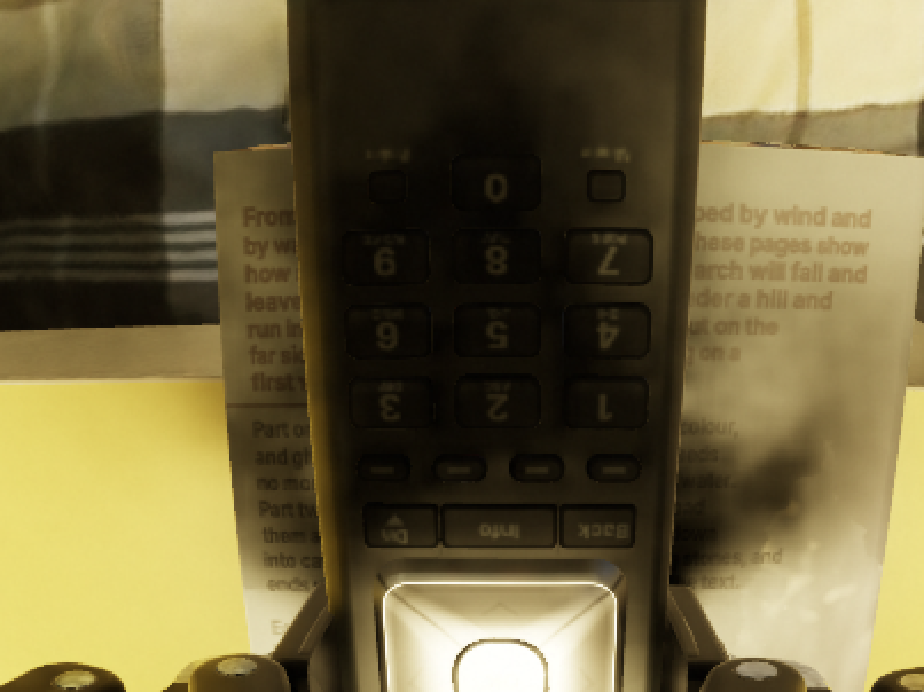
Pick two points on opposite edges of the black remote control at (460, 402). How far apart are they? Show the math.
Real size ~ 4.8 cm
Edge pixels: (307, 406), (682, 397)
Apparent size = sqrt((682 - 307)**2 + (406 - 397)**2) = 375 px
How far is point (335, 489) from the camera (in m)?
0.131
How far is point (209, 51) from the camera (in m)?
0.517
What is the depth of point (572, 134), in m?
0.115
